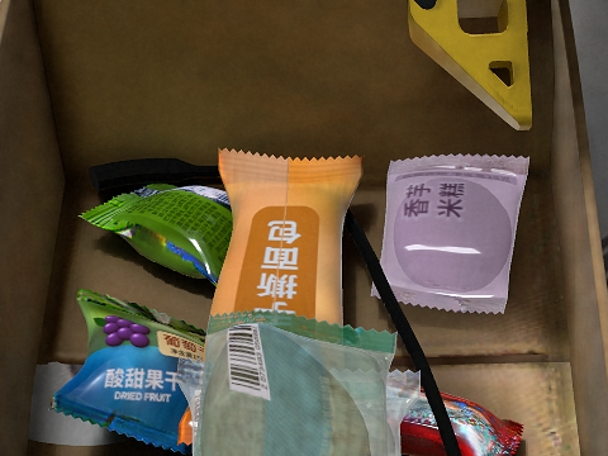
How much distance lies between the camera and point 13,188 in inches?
17.36

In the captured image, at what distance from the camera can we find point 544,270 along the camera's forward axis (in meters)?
0.482

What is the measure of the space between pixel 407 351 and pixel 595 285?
0.101m

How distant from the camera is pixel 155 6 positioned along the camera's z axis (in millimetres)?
468

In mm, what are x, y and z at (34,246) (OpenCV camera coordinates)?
(-75, 5, 467)

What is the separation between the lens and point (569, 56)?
419mm

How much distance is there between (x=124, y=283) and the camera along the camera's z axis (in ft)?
1.593

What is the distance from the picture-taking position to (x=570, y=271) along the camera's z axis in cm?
44.8

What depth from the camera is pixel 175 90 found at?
0.489m

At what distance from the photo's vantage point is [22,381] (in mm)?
447

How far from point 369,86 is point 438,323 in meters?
0.072

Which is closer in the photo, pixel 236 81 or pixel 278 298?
pixel 278 298

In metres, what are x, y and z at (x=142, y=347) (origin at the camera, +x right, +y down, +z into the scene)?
(-0.042, 0.031, 0.434)

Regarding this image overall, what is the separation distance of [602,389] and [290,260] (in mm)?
106

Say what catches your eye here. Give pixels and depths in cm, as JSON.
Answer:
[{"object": "pale purple snack packet", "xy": [443, 240], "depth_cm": 46.7}, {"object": "black cord", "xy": [388, 298], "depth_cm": 45.6}]

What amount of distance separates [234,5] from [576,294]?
125 millimetres

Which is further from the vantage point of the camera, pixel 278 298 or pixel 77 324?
pixel 77 324
